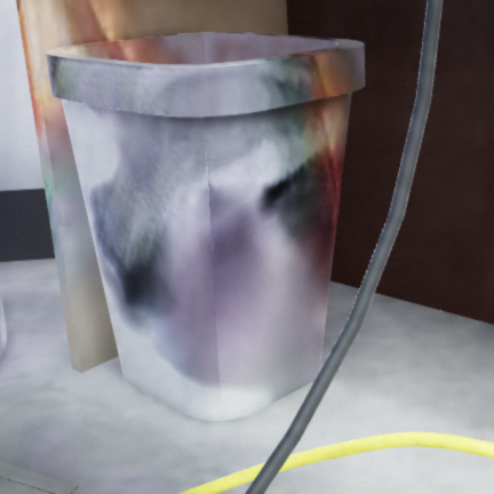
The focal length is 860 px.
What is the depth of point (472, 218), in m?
1.11
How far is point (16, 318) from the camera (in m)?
1.20
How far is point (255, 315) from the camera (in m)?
0.88
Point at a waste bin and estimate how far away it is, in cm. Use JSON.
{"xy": [245, 156], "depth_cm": 79.5}
